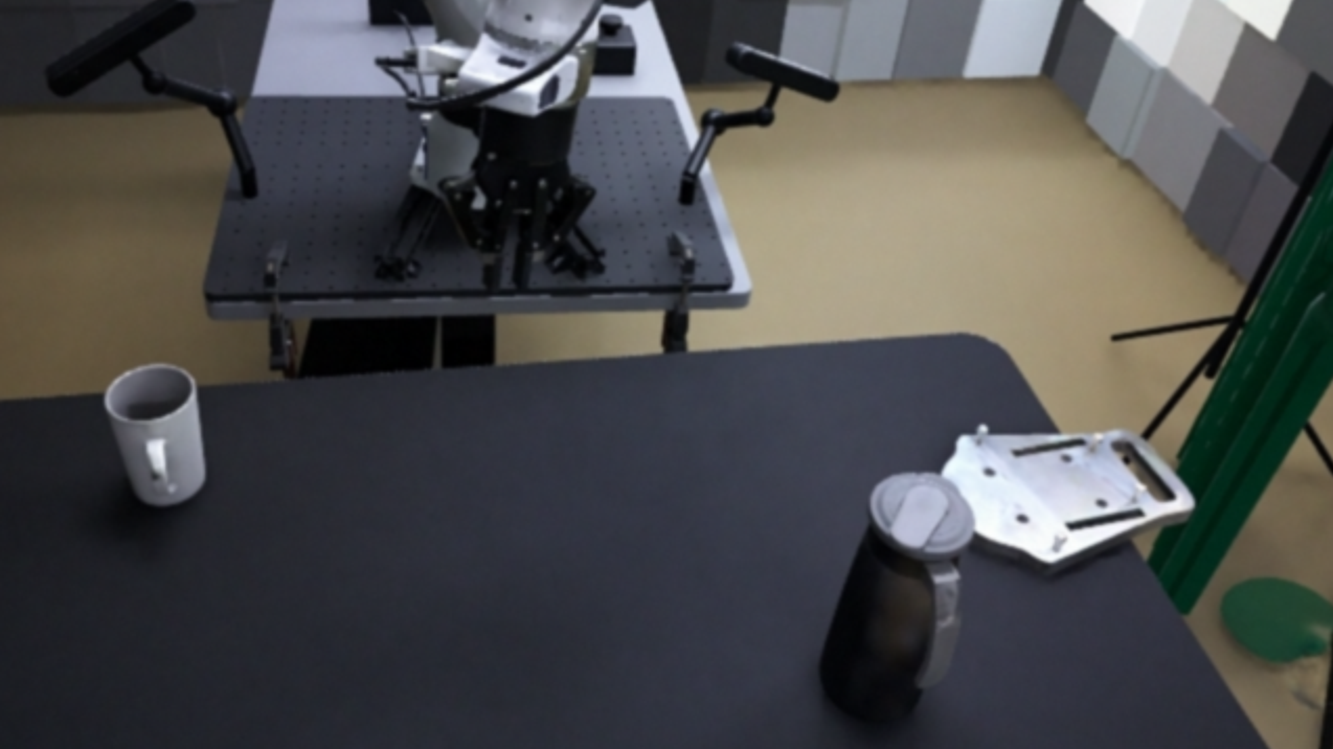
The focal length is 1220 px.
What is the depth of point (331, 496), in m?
1.281
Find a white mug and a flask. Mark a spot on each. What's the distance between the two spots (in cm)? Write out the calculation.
White mug: at (155, 440), depth ≈ 118.7 cm
Flask: at (861, 670), depth ≈ 107.5 cm
Difference in the image plane ≈ 69.0 cm
Depth difference = 118.7 - 107.5 = 11.2 cm
Distance = sqrt(difference in the image plane^2 + depth difference^2) = sqrt(69.0^2 + 11.2^2) = 69.9 cm
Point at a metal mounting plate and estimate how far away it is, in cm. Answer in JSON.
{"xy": [1076, 513], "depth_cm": 131.4}
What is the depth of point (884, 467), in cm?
137.7
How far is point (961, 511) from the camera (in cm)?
100.8
